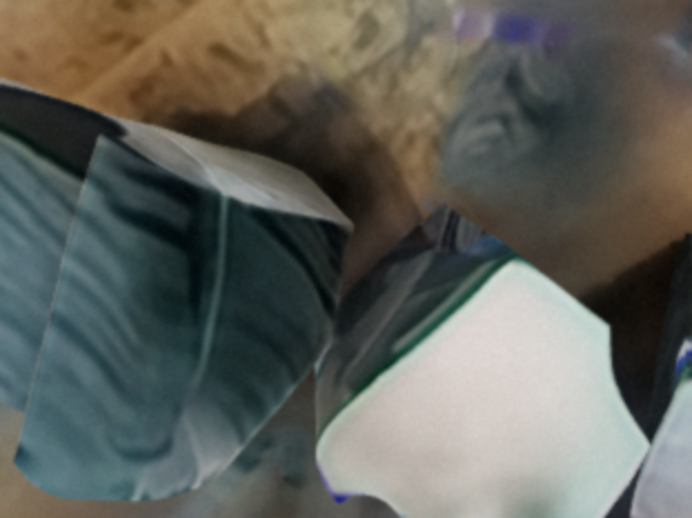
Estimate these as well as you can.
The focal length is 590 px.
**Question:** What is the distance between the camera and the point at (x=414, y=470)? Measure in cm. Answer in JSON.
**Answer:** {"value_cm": 19.4}

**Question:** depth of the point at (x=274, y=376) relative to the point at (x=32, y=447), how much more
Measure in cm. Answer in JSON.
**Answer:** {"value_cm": 5.7}

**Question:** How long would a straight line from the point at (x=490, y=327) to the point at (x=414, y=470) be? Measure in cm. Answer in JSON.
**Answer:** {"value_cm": 5.6}

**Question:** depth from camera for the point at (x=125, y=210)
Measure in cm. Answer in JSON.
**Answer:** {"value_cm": 16.7}

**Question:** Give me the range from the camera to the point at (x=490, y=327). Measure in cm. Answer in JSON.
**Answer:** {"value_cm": 17.8}

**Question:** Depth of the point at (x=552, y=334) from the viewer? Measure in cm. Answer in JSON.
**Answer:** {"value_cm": 18.0}

